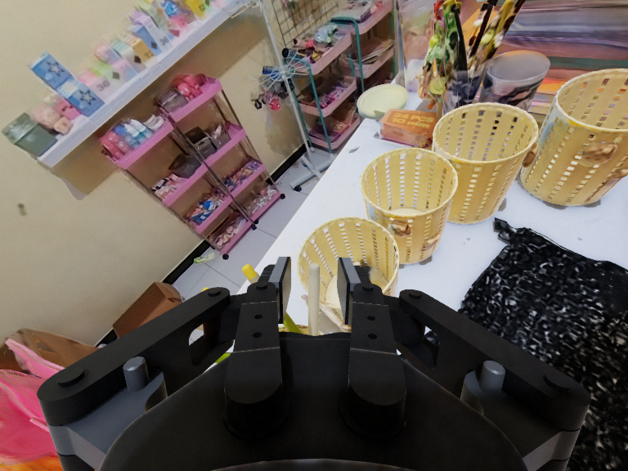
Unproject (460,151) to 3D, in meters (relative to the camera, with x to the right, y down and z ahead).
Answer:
(0.176, -0.100, 0.313)

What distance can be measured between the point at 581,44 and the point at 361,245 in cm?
30.4

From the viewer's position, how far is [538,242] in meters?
0.27

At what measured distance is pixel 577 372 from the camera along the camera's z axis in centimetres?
21.2

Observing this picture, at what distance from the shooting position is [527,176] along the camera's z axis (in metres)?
0.30

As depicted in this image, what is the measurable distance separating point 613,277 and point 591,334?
6.2cm

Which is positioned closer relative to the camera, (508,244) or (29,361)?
(29,361)

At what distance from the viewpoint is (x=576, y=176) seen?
0.25 m

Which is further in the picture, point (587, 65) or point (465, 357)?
point (587, 65)

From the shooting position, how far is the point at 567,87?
0.25 m

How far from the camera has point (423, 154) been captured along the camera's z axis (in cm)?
25.6

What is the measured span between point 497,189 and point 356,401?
275mm

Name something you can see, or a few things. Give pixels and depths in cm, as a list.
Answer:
- long thin stick [311, 294]: 16.8 cm
- yellow basket [475, 193]: 26.0 cm
- pale green lid [384, 94]: 46.5 cm

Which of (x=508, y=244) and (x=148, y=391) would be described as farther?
(x=508, y=244)

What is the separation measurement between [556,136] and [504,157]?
0.04m

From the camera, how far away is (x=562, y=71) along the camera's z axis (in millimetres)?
294

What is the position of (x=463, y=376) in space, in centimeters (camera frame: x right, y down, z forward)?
(4.7, 4.4, 8.2)

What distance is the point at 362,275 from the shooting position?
137 mm
